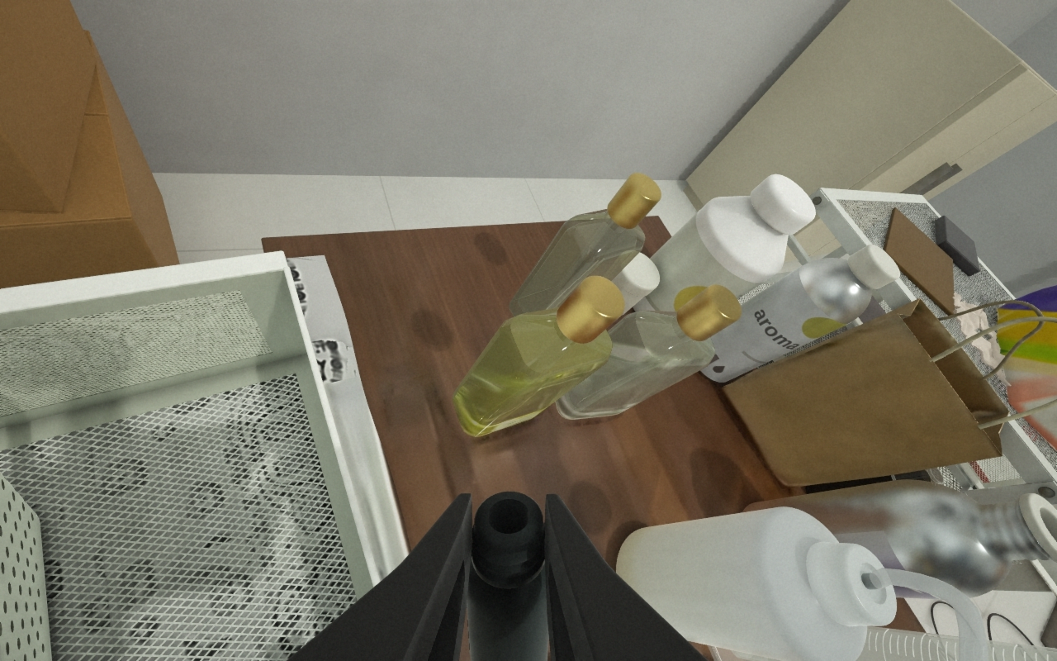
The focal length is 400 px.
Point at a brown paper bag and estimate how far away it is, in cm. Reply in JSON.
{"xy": [874, 393], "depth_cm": 34.6}
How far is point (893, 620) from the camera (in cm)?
40.5
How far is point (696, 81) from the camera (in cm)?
109.2
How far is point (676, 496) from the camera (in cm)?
37.3
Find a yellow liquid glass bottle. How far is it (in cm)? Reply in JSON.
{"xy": [533, 350], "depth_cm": 22.6}
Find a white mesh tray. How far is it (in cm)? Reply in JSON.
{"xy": [273, 297], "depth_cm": 21.3}
